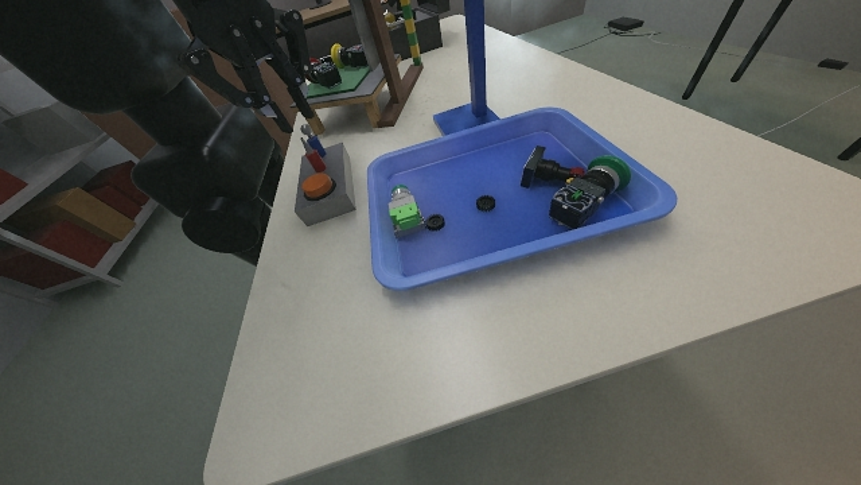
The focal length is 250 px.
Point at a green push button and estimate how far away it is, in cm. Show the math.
Location: (580, 193)
Edges: (576, 177), (599, 204)
Apparent span = sqrt((599 - 576)^2 + (204 - 177)^2) = 35 px
True span: about 3.3 cm
Distance = focal length * true span / apparent span = 250 * 3.3 / 35 = 23.6 cm
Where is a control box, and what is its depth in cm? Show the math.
Location: (332, 189)
Edges: (296, 194), (352, 175)
Apparent span = sqrt((352 - 296)^2 + (194 - 175)^2) = 59 px
True span: about 8.1 cm
Distance = focal length * true span / apparent span = 250 * 8.1 / 59 = 34.3 cm
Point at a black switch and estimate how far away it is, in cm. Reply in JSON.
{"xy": [541, 169], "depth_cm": 28.4}
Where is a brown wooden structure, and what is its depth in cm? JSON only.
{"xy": [378, 20], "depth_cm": 41.7}
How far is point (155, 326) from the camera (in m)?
1.240
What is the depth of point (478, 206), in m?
0.289
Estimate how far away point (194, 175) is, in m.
0.447
